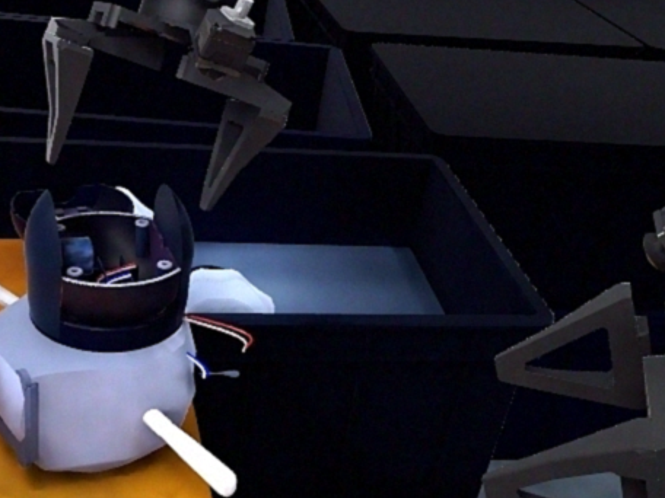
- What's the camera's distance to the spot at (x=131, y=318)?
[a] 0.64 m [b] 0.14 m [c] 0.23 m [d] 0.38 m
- a
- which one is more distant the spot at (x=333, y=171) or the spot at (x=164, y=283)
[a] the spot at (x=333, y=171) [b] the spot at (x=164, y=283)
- a
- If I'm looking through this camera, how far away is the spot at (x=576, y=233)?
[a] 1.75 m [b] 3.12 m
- a
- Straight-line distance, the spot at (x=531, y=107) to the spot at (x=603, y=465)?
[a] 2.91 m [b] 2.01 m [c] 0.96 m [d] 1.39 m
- d
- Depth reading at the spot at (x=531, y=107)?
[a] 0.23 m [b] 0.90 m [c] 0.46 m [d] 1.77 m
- d
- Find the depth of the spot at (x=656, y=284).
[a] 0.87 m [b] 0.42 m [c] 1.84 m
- c
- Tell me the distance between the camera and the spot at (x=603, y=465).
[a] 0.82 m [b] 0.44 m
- b
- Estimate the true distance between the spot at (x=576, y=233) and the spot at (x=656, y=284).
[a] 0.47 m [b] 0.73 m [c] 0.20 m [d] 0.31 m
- c
